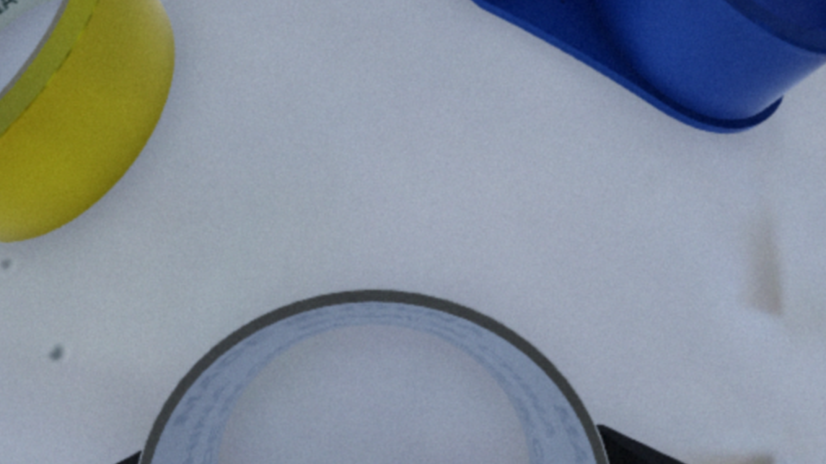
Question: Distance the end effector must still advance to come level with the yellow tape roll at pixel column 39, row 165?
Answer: 1.7 cm

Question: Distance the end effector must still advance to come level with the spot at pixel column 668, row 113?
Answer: 5.4 cm

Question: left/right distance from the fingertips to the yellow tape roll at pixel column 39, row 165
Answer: Left: 7.8 cm

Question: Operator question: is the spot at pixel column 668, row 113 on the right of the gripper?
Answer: Yes

